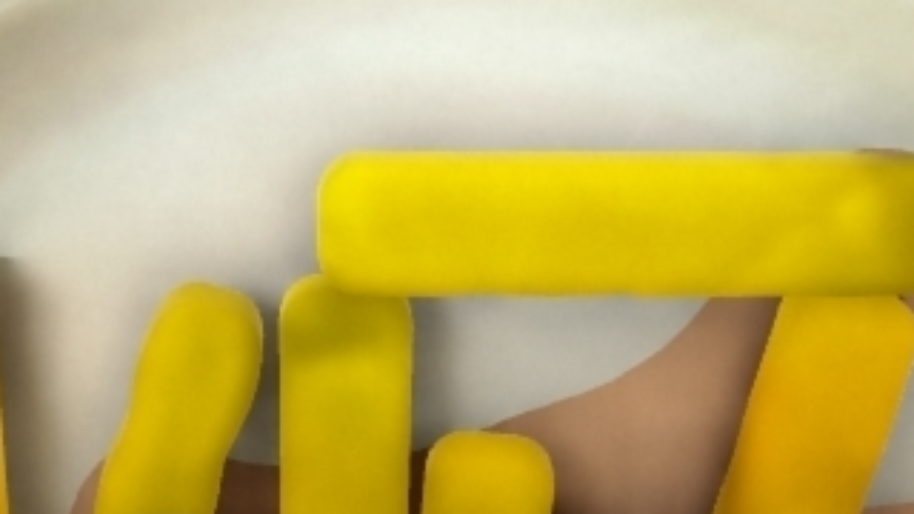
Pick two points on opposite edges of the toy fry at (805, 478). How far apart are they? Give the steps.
True size ≈ 1.2 cm
Opposite edges: (734, 455), (865, 499)
Apparent size = √((865 − 734)² + (499 − 455)²) = 138 px
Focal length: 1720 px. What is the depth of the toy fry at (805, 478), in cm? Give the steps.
Depth = focal length × true size ÷ apparent size = 1720 × 1.2 ÷ 138 = 15.0 cm
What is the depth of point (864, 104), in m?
0.143
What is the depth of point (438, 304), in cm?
15.2
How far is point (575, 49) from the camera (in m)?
0.143
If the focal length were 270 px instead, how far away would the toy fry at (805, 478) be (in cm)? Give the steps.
Depth = focal length × true size ÷ apparent size = 270 × 1.2 ÷ 138 = 2.3 cm
